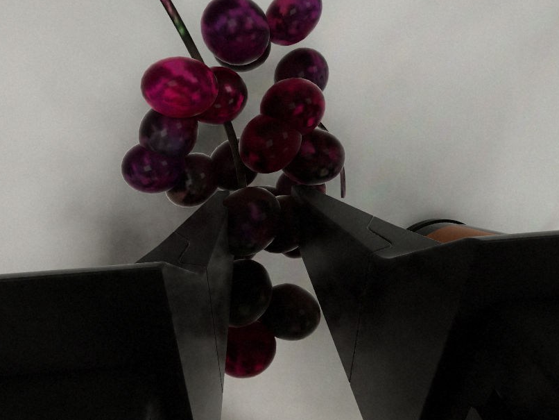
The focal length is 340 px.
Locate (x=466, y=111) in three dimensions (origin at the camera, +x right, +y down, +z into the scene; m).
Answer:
(0.101, -0.055, 0.203)

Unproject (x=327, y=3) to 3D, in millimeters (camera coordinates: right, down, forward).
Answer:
(20, -96, 161)

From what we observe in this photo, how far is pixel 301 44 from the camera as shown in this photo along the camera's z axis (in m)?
0.160

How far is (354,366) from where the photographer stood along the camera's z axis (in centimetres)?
7.8

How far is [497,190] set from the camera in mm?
222

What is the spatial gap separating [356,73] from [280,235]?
111 mm

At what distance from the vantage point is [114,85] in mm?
132

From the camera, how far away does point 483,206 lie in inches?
8.67

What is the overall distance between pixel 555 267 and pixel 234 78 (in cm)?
8.6

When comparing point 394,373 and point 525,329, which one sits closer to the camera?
point 525,329

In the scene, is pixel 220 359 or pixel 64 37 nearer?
pixel 220 359

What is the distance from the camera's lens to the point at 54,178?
129 mm

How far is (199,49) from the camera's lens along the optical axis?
14.3 centimetres

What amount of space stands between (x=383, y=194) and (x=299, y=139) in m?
0.103

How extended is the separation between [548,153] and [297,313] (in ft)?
0.700

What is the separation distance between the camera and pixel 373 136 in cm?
18.3

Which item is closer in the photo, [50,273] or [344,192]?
[50,273]

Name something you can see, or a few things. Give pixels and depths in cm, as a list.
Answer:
- grapes (258,312): 9.9 cm
